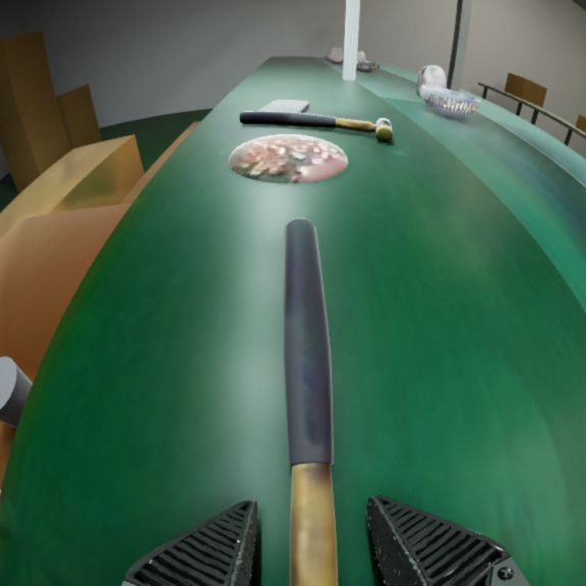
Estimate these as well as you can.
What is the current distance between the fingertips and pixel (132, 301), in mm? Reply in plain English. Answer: The gap between the jaw tips and pixel (132, 301) is about 149 mm.
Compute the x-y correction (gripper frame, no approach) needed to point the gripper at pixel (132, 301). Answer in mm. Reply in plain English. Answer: To line the gripper up with pixel (132, 301) in its own frame, it should move 104 mm left and 65 mm up.
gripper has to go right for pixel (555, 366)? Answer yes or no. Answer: Yes.
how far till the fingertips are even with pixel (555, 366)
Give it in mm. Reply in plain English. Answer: The along-axis distance from the fingertips to pixel (555, 366) works out to 41 mm.
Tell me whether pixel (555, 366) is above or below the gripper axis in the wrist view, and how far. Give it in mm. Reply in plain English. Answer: The up/down offset of pixel (555, 366) from the tool axis, in the gripper's frame, is 28 mm up.
